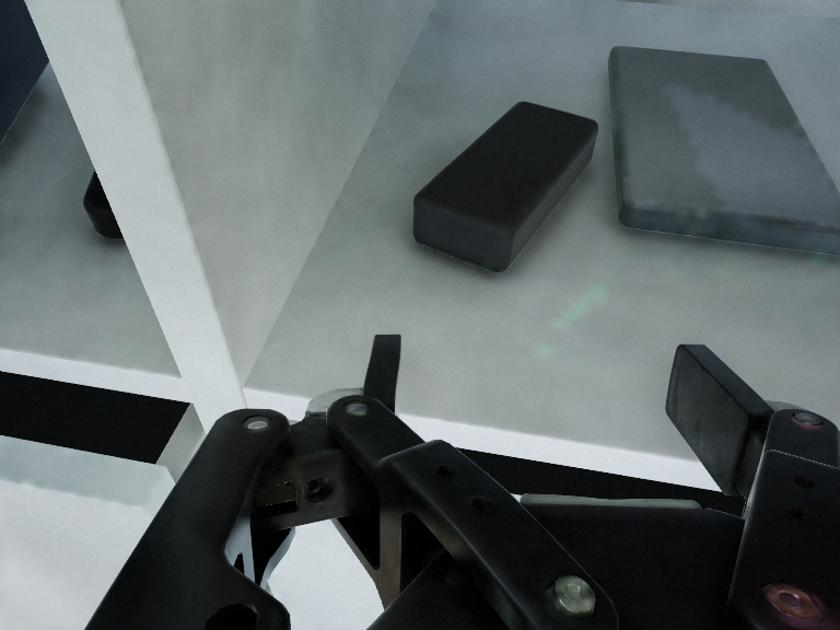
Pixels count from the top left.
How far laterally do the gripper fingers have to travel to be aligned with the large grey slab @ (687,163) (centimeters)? Right: 9.3 cm.
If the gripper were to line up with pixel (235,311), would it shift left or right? Left.
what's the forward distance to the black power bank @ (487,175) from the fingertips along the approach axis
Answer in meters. 0.099 m.
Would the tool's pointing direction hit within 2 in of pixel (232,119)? No.
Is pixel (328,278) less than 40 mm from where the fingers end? No.
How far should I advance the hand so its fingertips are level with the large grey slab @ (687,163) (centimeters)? 13.3 cm.
